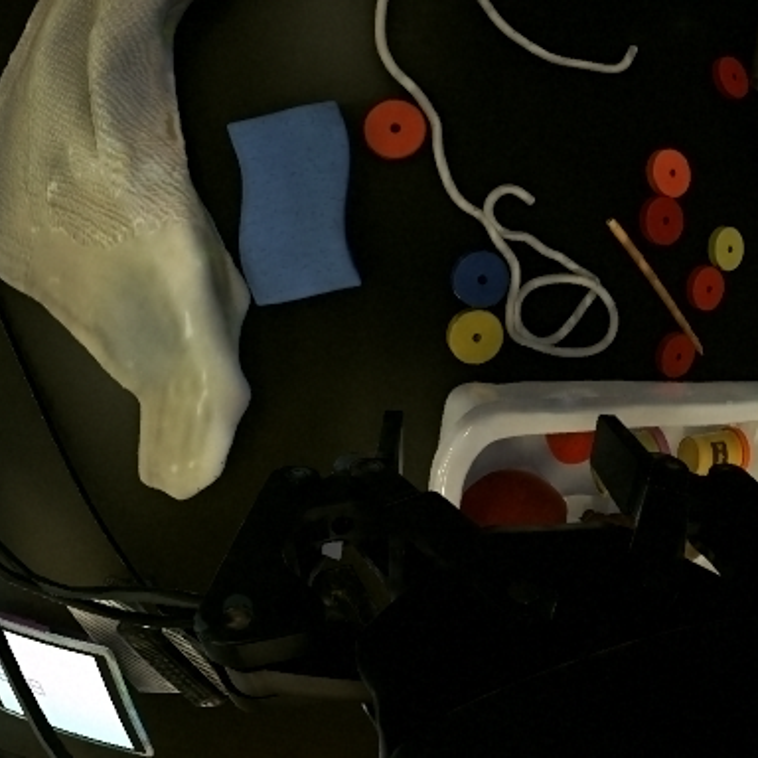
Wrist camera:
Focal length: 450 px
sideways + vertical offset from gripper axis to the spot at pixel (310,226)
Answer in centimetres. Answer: Left by 9.2 centimetres, up by 7.7 centimetres
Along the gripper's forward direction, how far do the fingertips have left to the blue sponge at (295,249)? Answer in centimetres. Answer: 9.6 centimetres
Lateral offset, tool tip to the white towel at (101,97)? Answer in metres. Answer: Left by 0.199 metres
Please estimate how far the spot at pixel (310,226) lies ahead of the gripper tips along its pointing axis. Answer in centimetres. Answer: 9.7 centimetres
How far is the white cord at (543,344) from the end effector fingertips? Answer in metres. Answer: 0.138 metres
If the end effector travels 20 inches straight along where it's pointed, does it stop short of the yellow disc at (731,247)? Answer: No
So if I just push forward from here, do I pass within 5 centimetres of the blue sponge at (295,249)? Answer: No
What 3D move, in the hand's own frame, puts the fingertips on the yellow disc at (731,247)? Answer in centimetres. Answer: Right by 22.3 centimetres, up by 7.5 centimetres, forward by 15.7 centimetres
